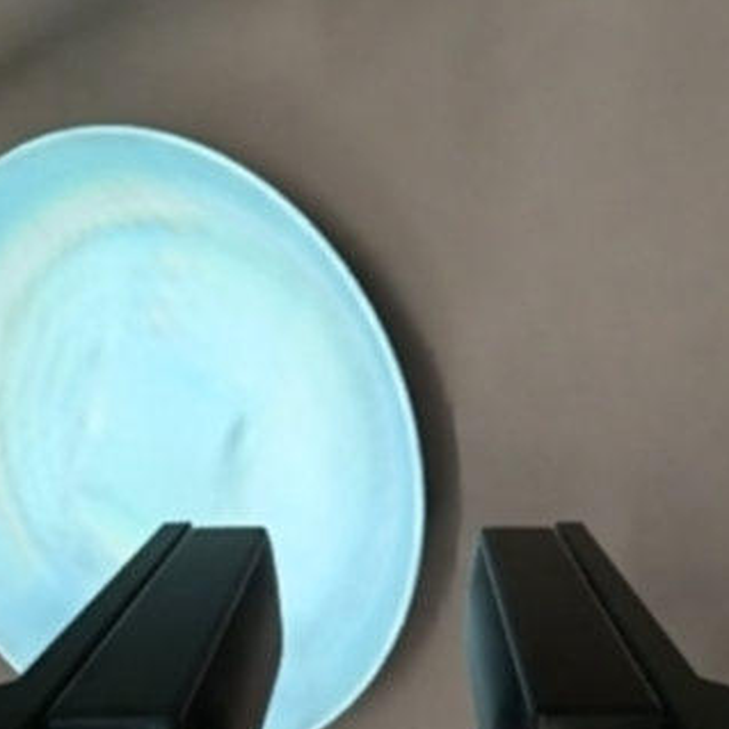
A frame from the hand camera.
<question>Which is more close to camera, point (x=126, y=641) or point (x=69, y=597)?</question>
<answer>point (x=126, y=641)</answer>
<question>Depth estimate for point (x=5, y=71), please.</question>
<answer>24.3 centimeters</answer>
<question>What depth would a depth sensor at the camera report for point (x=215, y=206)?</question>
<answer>21.0 centimeters</answer>
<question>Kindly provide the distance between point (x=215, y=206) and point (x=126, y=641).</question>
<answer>15.7 centimeters</answer>
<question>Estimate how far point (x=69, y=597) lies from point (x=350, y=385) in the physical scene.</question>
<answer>13.7 centimeters</answer>
